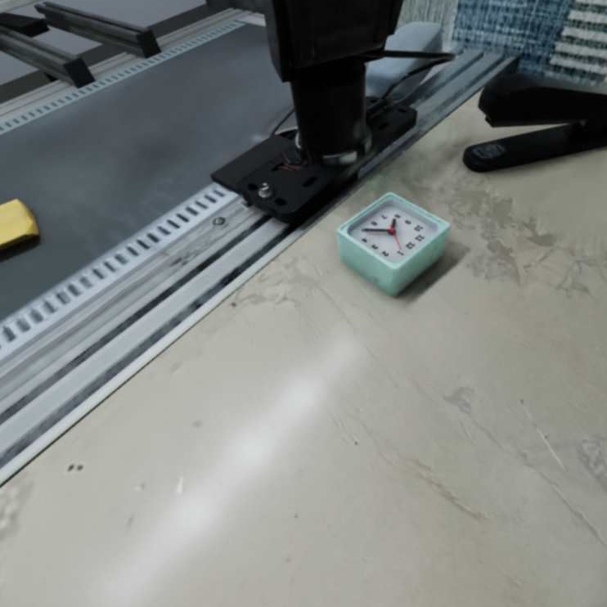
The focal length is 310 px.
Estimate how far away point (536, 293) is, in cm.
21.7
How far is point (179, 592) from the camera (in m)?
0.148
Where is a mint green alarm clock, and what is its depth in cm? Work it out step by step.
Pixel: (395, 249)
Endpoints: (356, 214), (429, 267)
Apparent size = √((429 - 356)² + (267 - 214)²) = 90 px
True size ≈ 6.6 cm
Distance = focal length × true size / apparent size = 310 × 6.6 / 90 = 22.7 cm
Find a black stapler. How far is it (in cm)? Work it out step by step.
Pixel: (537, 105)
Endpoints: (541, 77), (557, 157)
Apparent size = √((557 - 541)² + (157 - 77)²) = 82 px
True size ≈ 6.9 cm
Distance = focal length × true size / apparent size = 310 × 6.9 / 82 = 26.1 cm
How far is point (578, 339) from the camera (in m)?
0.197
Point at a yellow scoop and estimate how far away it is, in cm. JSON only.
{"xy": [12, 230], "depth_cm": 30.3}
